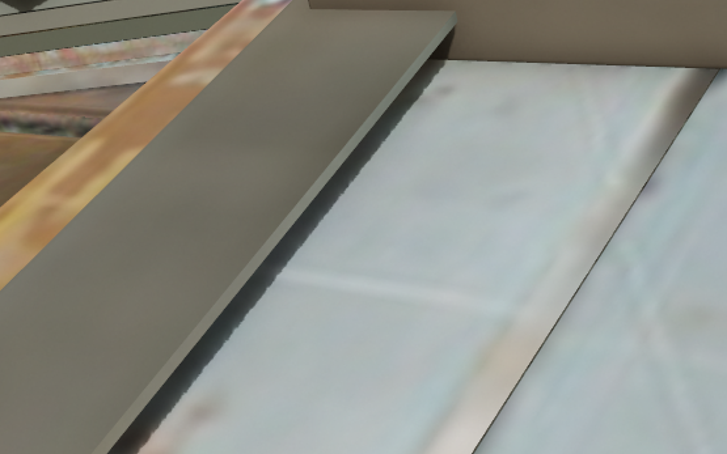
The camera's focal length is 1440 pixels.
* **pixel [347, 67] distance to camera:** 0.187m
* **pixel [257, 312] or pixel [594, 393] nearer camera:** Pixel [594, 393]
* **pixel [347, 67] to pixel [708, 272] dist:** 0.058m
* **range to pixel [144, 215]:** 0.166m
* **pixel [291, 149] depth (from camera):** 0.172m
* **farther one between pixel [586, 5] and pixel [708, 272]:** Pixel [586, 5]
